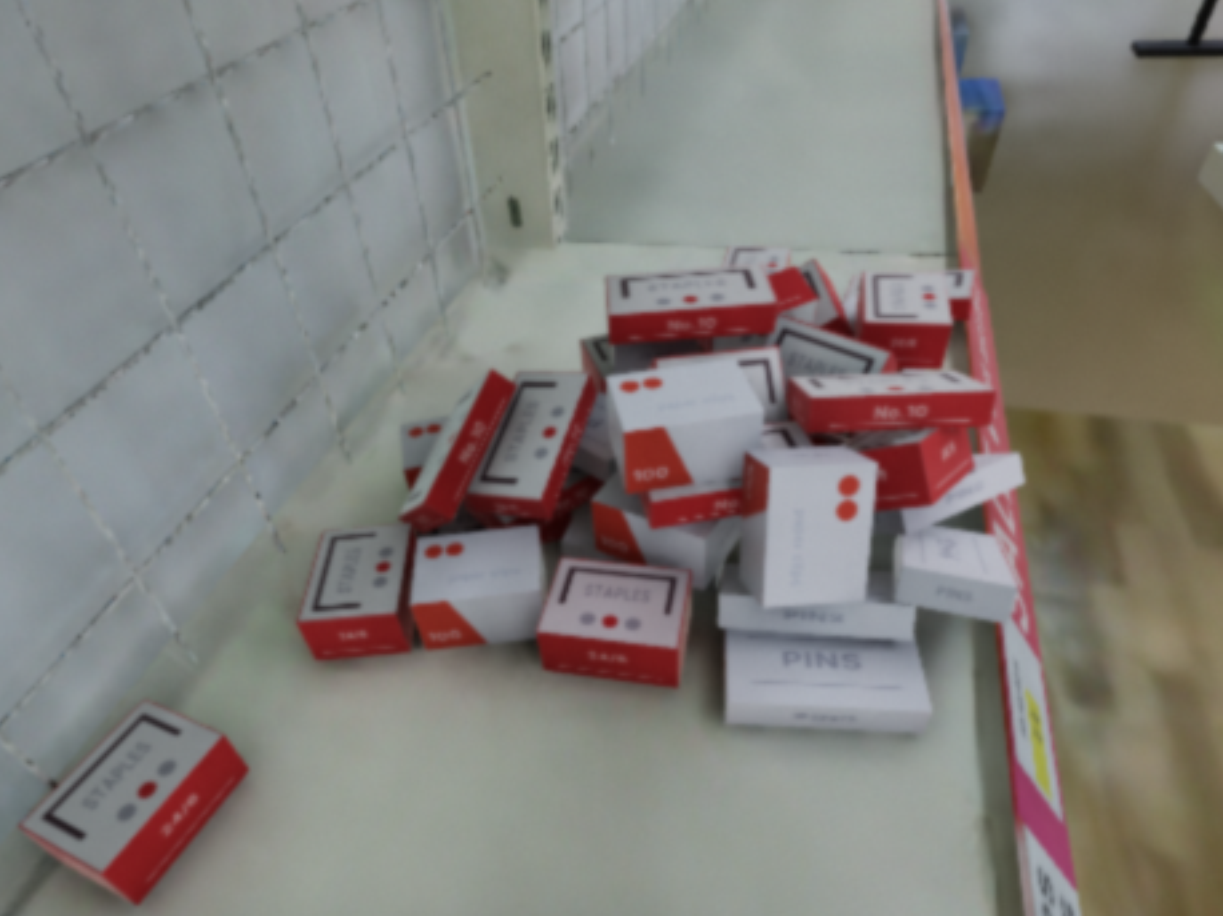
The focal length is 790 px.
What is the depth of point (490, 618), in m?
0.308
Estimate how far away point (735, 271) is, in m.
0.339
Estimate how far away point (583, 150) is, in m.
0.739
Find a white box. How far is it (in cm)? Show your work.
Position in the image: (834, 498)
Endpoints: (804, 605), (811, 446)
Span in pixels = sqrt((811 - 804)**2 + (605 - 446)**2) = 159 px
Actual span ~ 5.6 cm
Depth = focal length * actual span / span in pixels = 790 * 5.6 / 159 = 27.8 cm
